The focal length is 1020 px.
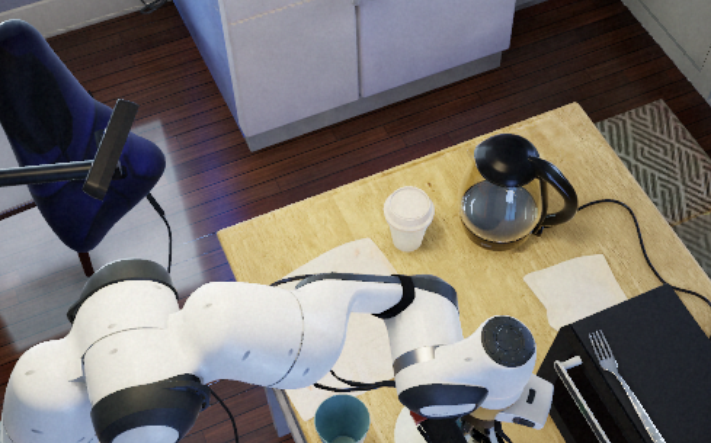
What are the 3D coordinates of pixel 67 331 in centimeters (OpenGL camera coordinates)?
(-80.1, -30.7, -284.7)

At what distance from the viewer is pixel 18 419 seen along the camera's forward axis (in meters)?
1.11

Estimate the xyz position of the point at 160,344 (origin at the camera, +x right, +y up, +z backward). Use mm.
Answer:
(-203, -129, -1068)

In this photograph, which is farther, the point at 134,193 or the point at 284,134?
the point at 284,134

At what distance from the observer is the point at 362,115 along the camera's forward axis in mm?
3277

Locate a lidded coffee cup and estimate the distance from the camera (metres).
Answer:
(406,205), 1.830 metres

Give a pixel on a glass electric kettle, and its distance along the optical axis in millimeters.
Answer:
(490, 177), 1757 millimeters

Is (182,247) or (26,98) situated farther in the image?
(182,247)

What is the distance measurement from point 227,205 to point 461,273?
1.34 metres

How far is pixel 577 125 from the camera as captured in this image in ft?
6.83

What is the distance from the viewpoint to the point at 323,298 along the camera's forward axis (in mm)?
1168

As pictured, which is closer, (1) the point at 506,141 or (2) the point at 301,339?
(2) the point at 301,339

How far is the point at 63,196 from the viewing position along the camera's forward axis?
2.31 meters

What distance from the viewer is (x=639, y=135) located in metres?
3.21

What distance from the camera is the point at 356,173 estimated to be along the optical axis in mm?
3147

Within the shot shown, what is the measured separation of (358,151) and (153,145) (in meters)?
0.82

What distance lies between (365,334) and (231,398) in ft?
3.33

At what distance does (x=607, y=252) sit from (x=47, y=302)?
1677mm

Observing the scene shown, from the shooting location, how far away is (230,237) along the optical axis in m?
1.94

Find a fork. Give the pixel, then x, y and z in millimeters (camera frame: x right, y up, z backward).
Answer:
(656,437), at (437, -315, -1488)
